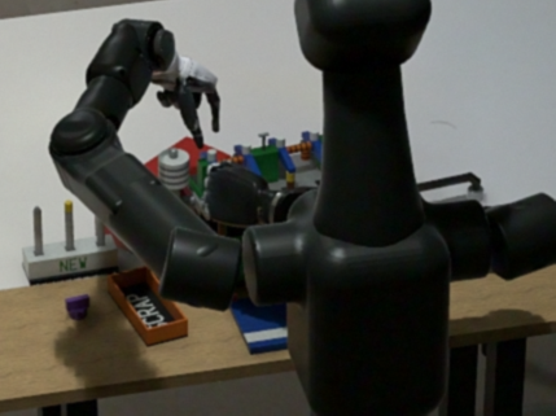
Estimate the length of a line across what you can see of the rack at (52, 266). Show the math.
Real size: about 13.8 cm
Opposite edges: (23, 267), (117, 252)
Apparent size = sqrt((117 - 23)^2 + (267 - 252)^2) = 95 px
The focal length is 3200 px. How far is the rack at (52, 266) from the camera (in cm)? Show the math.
Depth = focal length * real size / apparent size = 3200 * 13.8 / 95 = 464.8 cm
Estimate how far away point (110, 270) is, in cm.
462.6
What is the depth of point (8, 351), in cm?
447.1
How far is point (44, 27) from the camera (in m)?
5.226
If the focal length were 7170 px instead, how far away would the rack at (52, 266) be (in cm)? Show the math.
Depth = focal length * real size / apparent size = 7170 * 13.8 / 95 = 1041.5 cm
